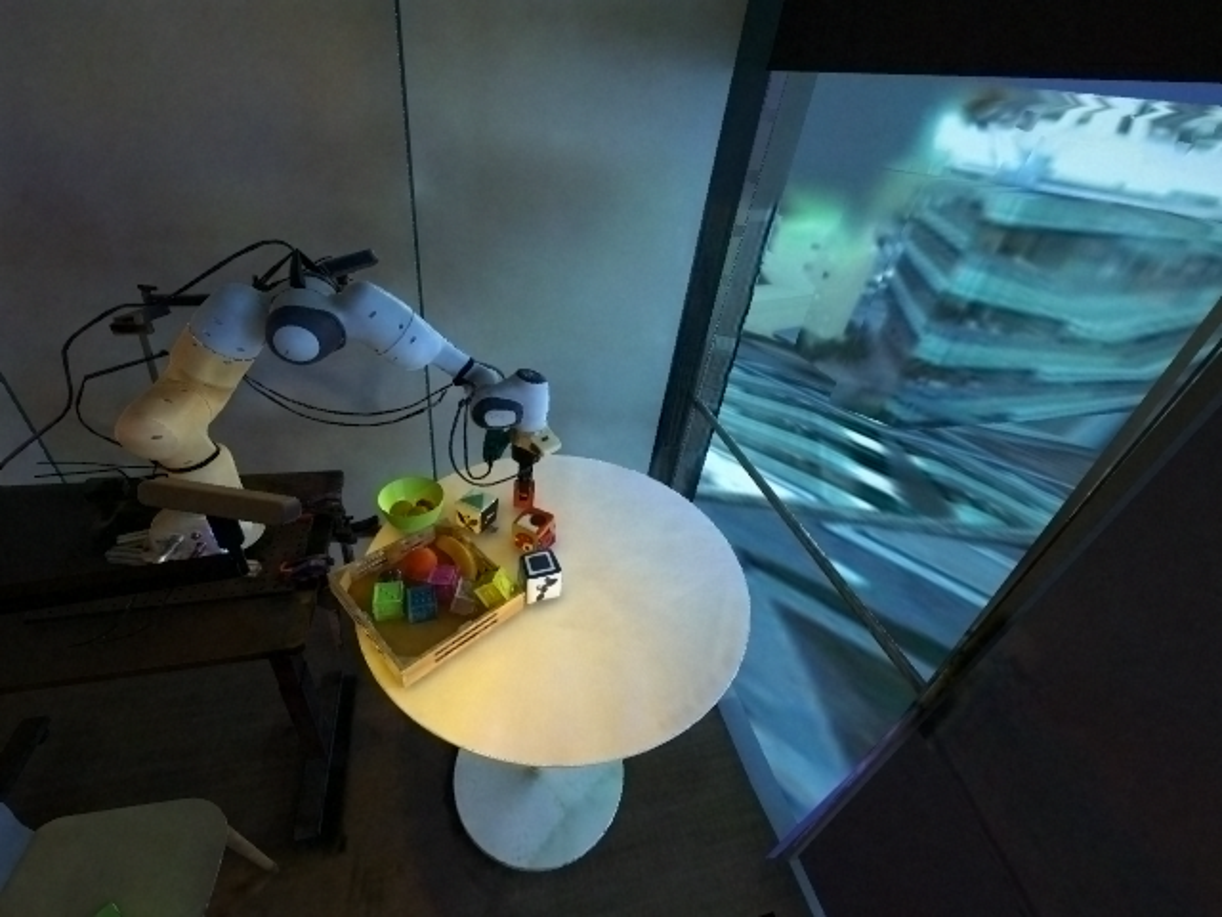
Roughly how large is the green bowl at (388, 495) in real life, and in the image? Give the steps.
Actual size ~ 15.7 cm
Edges: (383, 517), (442, 487)
Size in the image = sqrt((442 - 383)**2 + (517 - 487)**2) = 66 px
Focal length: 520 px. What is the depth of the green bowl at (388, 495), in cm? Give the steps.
Depth = focal length * actual size / size in the image = 520 * 15.7 / 66 = 123.7 cm
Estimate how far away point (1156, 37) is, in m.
0.759
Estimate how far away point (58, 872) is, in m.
1.154
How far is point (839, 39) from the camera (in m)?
1.352
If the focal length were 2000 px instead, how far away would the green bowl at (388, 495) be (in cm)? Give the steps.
Depth = focal length * actual size / size in the image = 2000 * 15.7 / 66 = 475.8 cm
